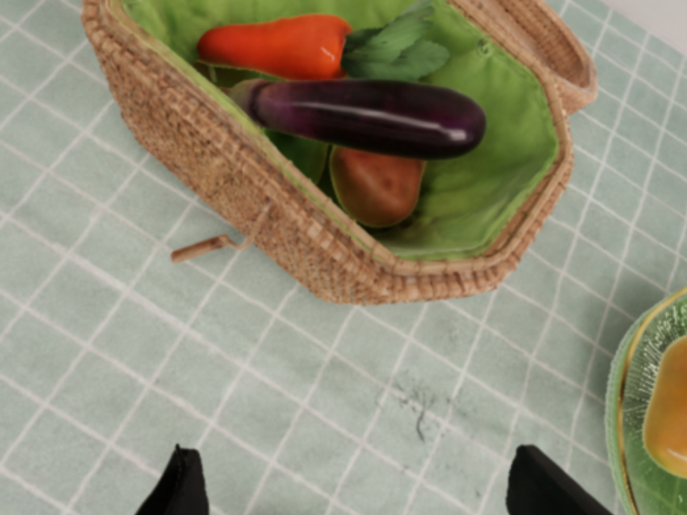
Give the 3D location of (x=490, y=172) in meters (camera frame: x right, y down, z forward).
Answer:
(0.090, -0.055, 0.253)

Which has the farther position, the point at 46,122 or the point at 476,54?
the point at 46,122

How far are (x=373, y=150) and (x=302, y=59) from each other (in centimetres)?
6.8

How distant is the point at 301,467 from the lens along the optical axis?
0.274m

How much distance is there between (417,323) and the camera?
1.021 feet

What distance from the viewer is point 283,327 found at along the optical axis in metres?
0.279

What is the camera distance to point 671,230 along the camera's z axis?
39.8 cm

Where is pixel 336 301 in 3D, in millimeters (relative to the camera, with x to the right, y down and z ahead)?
(-7, 27, 258)

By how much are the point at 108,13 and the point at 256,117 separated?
9.2 centimetres

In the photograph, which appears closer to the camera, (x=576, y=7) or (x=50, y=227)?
(x=50, y=227)

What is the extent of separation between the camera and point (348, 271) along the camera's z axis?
182 millimetres

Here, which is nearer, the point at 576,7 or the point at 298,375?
the point at 298,375

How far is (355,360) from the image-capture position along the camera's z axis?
29.3 centimetres

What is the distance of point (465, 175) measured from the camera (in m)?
0.274

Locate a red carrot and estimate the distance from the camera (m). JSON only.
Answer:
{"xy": [310, 40], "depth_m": 0.209}

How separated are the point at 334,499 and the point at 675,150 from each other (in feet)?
1.465

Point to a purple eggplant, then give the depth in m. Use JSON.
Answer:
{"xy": [439, 116], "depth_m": 0.207}

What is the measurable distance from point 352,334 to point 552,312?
0.548 ft

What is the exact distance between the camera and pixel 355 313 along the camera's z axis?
0.298 m
